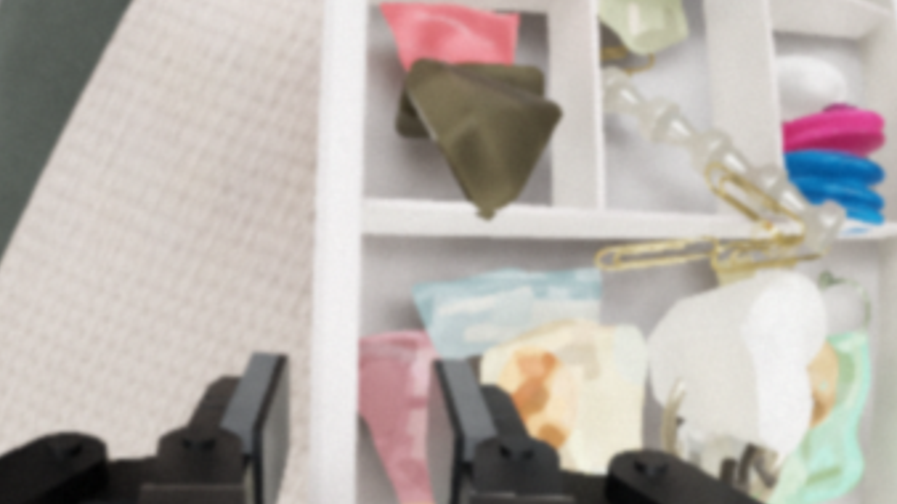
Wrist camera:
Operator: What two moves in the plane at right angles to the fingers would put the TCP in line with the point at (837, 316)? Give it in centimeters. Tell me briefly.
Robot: It needs 12.6 cm right and 0.0 cm up.
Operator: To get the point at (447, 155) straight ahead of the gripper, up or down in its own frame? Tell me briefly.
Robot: It's up.
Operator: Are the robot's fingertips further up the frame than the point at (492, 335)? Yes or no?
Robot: No.
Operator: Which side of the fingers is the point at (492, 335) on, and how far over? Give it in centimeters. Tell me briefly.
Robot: 2.8 cm right or so.
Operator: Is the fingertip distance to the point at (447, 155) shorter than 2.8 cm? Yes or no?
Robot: No.
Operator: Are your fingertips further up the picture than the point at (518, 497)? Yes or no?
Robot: Yes.
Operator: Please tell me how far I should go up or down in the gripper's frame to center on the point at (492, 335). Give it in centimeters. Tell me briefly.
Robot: Just 0.7 cm up.
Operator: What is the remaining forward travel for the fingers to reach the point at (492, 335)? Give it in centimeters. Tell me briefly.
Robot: 2.6 cm.
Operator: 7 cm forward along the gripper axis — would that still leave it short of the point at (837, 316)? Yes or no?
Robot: No.
